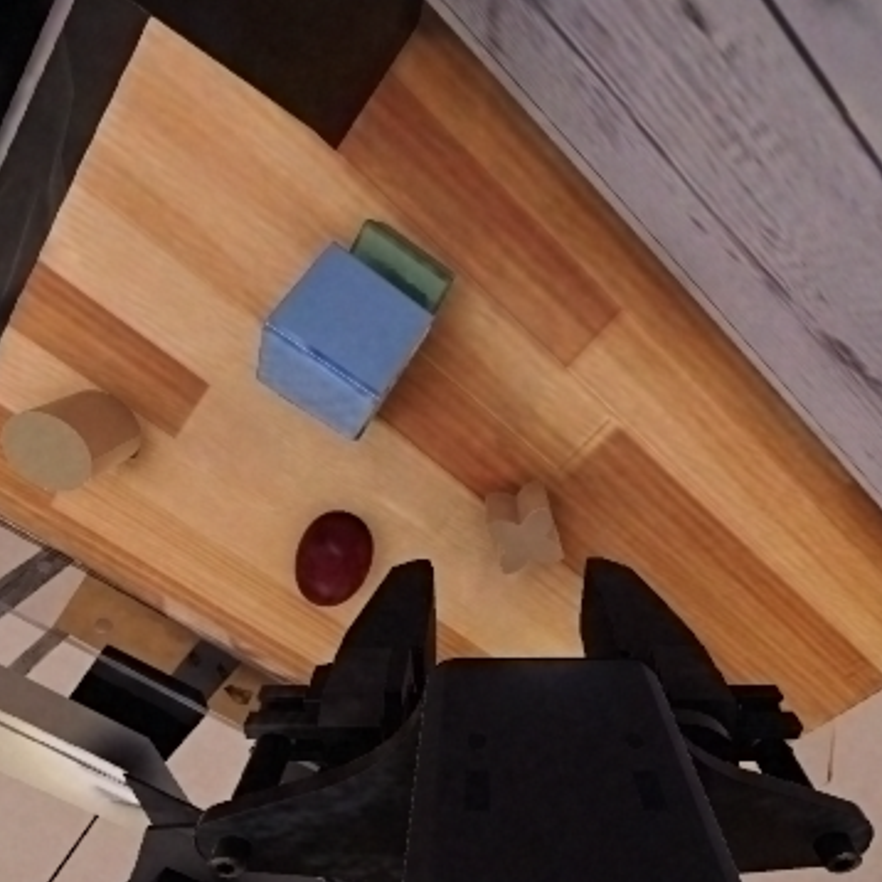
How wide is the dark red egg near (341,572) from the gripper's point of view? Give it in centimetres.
I'd say 3.1 cm.
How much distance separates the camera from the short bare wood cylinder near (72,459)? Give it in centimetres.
17.6 cm, roughly.
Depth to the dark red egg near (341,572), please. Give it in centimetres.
It's about 21.4 cm away.
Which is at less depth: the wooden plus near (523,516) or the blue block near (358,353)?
Pretty sure it's the blue block.
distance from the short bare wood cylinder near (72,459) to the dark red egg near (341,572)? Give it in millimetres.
~100 mm
